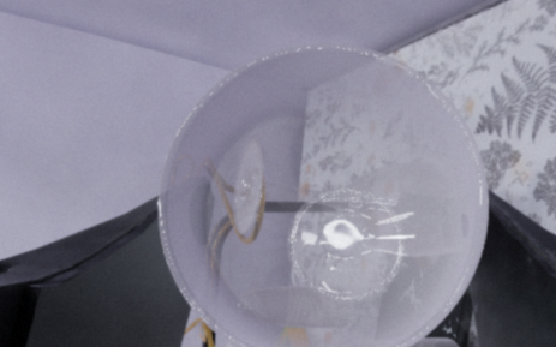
Tell me the distance between the camera and the wine glass @ [259, 191]. I need it in inches. Reply in plain English.
Answer:
Depth: 7.1 inches.
What's the distance from my viewpoint to point [150, 305]? I need it in inches. Reply in plain English.
Answer:
I'd estimate 4.5 inches.
quick q: point [515, 241] farther from cam than point [549, 90]? Reply YES or NO.
Answer:
NO.
Which one is deeper in the image, point [543, 15] or point [513, 246]? Reply in plain English.
Answer:
Probably point [543, 15].
